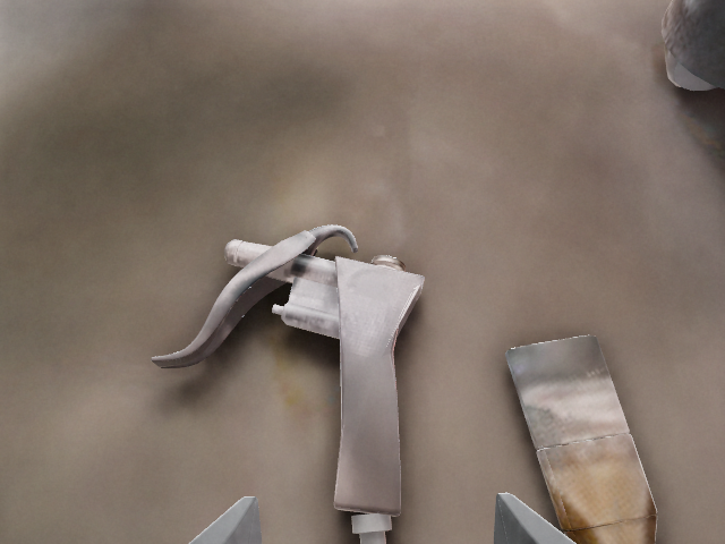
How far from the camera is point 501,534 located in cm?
10.0

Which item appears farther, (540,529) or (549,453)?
(549,453)

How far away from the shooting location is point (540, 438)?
0.189 metres

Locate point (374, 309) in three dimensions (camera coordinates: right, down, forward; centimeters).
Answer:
(0.5, 1.5, 20.4)

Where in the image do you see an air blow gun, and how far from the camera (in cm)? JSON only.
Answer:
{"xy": [365, 299], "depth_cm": 20.6}

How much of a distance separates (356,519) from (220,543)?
0.103 m

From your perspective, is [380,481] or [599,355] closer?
[380,481]

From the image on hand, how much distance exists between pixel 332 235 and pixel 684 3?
0.205 metres

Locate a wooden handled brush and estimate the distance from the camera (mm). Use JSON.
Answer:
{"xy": [559, 374], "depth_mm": 197}

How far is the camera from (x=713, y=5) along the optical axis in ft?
0.748

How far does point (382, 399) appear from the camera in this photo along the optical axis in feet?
0.616

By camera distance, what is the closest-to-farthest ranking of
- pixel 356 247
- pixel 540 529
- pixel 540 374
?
pixel 540 529 < pixel 540 374 < pixel 356 247

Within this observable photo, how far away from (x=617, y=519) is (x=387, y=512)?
3.18 inches

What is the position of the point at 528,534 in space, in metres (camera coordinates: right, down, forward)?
(0.027, 0.043, 0.083)

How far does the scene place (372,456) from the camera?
0.179m

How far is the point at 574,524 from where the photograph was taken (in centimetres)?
17.5

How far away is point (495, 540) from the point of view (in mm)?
104

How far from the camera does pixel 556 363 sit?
0.199 m
